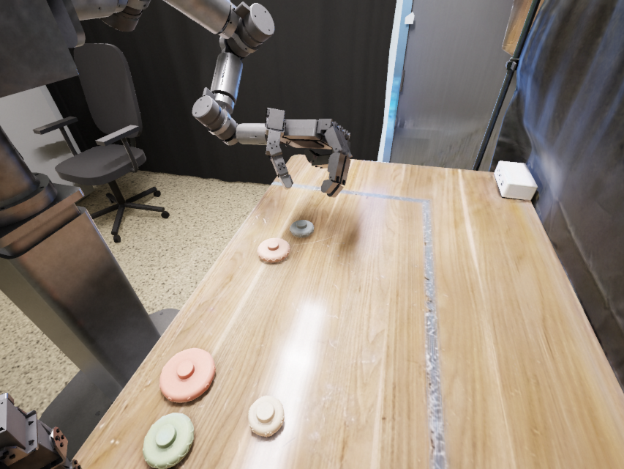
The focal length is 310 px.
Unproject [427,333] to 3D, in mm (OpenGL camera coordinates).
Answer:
(204, -174, -552)

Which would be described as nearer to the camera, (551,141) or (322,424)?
(322,424)

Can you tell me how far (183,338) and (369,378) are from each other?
331mm

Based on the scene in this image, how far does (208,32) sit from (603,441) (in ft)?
8.166

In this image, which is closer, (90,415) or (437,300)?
(437,300)

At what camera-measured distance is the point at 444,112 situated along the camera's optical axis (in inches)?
79.33

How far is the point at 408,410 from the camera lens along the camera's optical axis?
0.455 meters

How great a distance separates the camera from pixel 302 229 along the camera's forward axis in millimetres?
760

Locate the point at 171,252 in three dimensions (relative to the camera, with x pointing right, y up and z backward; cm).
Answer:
(-93.3, -11.8, -203.6)

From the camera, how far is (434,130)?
209.7 cm

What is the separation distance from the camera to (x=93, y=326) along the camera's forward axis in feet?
1.973

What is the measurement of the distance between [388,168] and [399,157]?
53.17 inches

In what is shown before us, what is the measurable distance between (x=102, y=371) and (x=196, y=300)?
30.0 cm

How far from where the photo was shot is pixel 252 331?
1.844 ft

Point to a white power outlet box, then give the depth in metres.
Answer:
(519, 179), 0.860 metres

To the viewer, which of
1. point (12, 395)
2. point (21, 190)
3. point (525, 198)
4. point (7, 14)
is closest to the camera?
point (7, 14)

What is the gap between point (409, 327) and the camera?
56.3 centimetres

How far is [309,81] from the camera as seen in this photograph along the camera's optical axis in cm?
204.5
